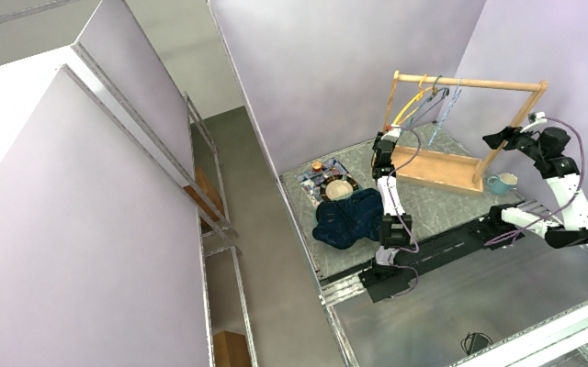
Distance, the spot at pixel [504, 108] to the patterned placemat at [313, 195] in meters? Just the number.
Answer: 1.068
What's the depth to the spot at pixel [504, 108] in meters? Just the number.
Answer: 1.173
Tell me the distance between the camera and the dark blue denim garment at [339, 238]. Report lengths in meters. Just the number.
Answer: 1.106
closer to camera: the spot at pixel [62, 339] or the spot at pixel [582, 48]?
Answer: spot at pixel [62, 339]
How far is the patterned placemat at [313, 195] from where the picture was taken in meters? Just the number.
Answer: 1.422
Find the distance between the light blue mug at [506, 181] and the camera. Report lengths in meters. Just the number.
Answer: 1.227
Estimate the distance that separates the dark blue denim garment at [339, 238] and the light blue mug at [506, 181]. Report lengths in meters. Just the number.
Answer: 0.946
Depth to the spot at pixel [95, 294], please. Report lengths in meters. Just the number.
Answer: 0.604
